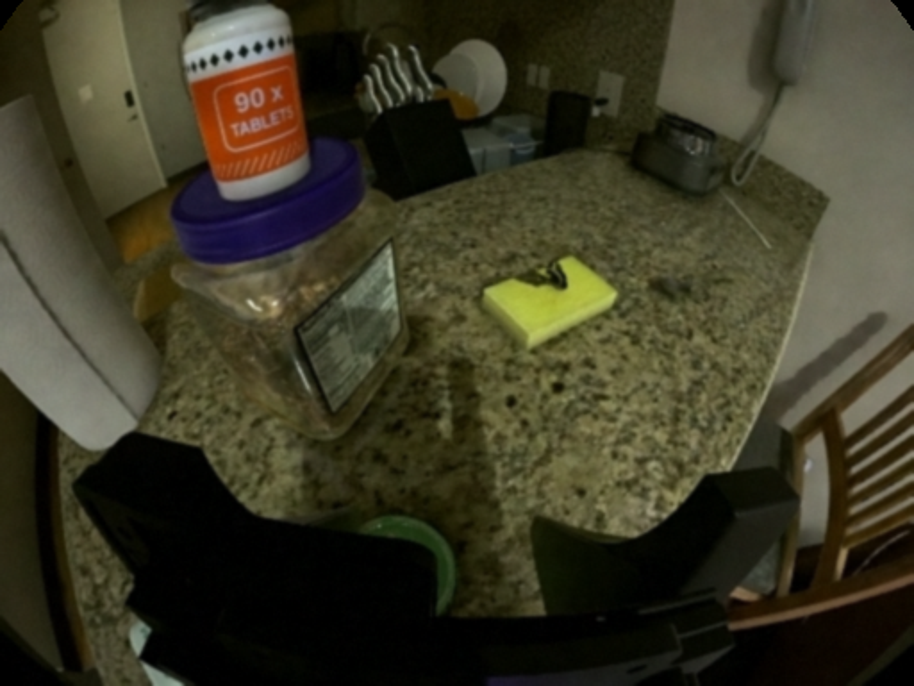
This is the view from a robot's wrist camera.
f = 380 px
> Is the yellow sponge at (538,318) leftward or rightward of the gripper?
I'm going with right.
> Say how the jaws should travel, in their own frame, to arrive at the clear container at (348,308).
Using the gripper's own axes, the move from the fingertips to the clear container at (348,308) is 2.3 inches to the left, 2.5 inches up and 3.7 inches forward.
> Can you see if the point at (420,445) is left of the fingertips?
yes
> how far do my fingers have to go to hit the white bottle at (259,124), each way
That's 3.1 inches to the left, 6.4 inches up and 1.8 inches forward.
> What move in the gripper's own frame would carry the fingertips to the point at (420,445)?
In the end effector's own frame, reaching the point at (420,445) takes a move of 0.9 inches to the left, 1.6 inches down and 4.0 inches forward.
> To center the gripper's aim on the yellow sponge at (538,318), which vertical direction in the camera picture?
Nudge it up.
